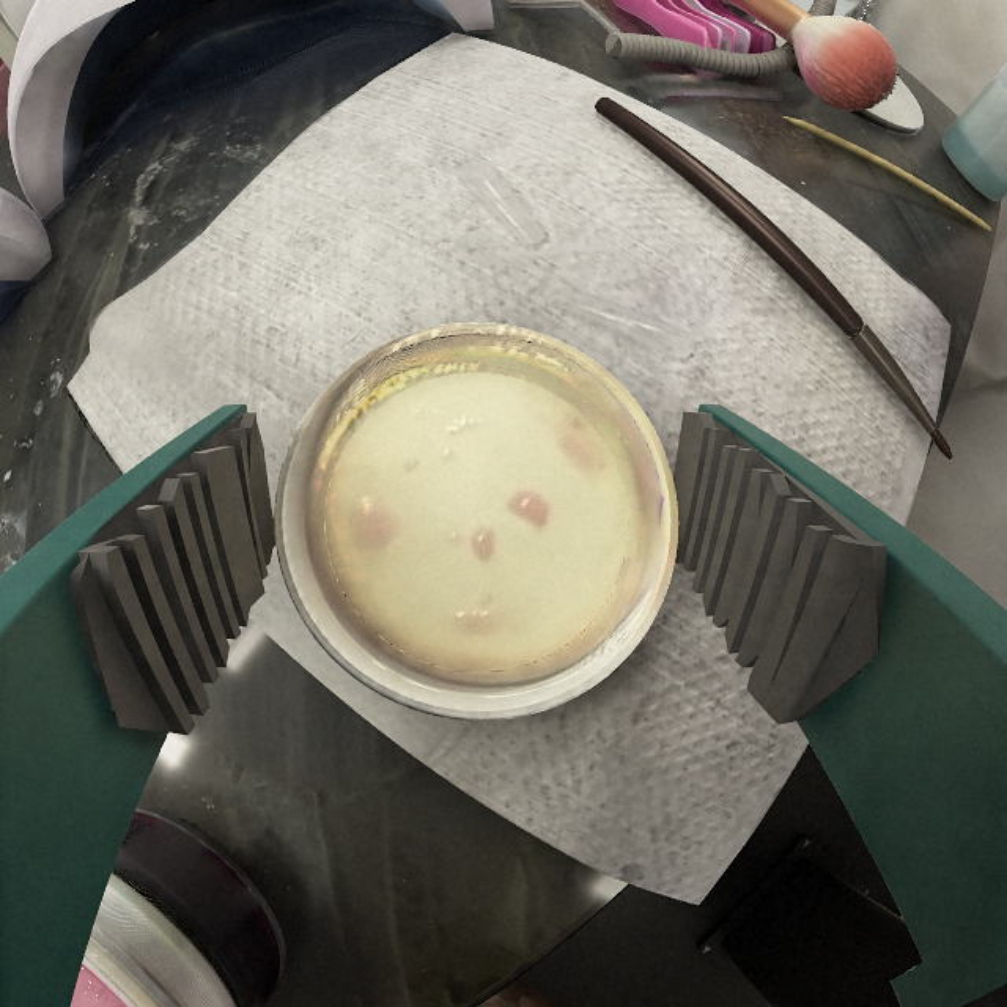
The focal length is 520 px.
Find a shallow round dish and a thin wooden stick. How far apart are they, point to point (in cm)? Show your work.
Shallow round dish: at (414, 507), depth ≈ 8.4 cm
Thin wooden stick: at (823, 132), depth ≈ 14.3 cm
Offset in the image plane ≈ 20.5 cm
Depth offset = 14.3 − 8.4 = 5.9 cm
Distance = √(offset in the image plane² + depth offset²) = √(20.5² + 5.9²) = 21.3 cm
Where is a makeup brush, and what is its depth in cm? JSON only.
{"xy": [842, 63], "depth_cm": 11.2}
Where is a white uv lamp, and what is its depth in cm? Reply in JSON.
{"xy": [36, 143], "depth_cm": 9.3}
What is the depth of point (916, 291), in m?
0.132
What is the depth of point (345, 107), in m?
0.130
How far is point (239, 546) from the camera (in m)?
0.062
